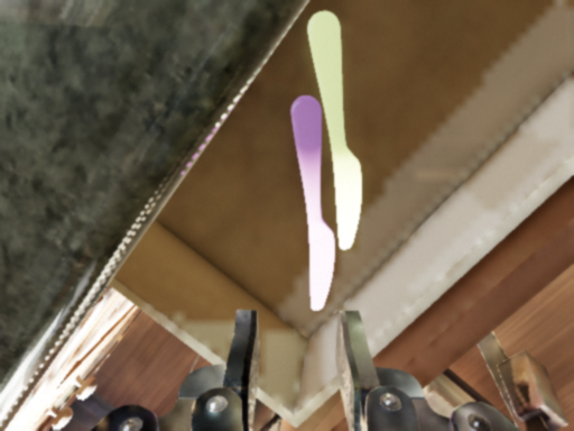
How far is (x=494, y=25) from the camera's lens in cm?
27.2

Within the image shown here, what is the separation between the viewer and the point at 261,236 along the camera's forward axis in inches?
13.40

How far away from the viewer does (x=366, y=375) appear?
11.3 centimetres

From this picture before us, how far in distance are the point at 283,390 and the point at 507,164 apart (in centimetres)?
21.3

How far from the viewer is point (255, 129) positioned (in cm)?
31.6

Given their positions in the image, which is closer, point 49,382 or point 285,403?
point 285,403

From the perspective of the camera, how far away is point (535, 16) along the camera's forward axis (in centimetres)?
26.8

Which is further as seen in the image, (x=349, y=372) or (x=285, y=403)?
(x=285, y=403)

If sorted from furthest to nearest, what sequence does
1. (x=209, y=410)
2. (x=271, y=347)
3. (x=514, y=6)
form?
(x=271, y=347)
(x=514, y=6)
(x=209, y=410)

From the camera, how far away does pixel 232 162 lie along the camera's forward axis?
326mm

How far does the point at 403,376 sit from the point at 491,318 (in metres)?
0.120

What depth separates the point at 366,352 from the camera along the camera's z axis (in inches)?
4.77

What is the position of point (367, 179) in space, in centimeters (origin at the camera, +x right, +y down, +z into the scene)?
(6.1, -2.8, 31.4)

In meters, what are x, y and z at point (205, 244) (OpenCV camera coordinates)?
(-0.069, 0.024, 0.350)

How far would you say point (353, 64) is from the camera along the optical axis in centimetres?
29.2

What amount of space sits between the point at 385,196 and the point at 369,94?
0.077 m

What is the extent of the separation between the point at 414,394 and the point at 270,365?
0.206 metres
